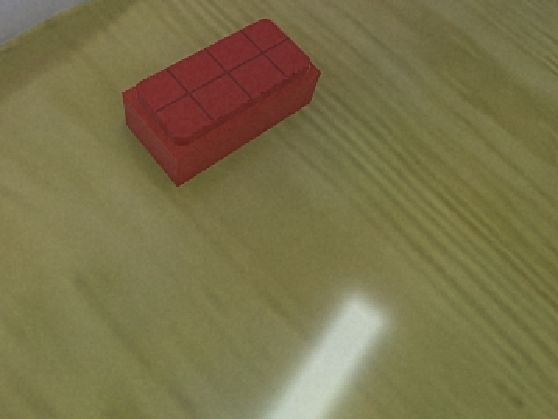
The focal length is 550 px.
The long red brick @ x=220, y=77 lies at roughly 0.181 m from the camera.
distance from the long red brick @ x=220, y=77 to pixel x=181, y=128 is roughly 0.025 m
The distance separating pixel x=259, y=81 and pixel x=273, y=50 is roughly 0.015 m.
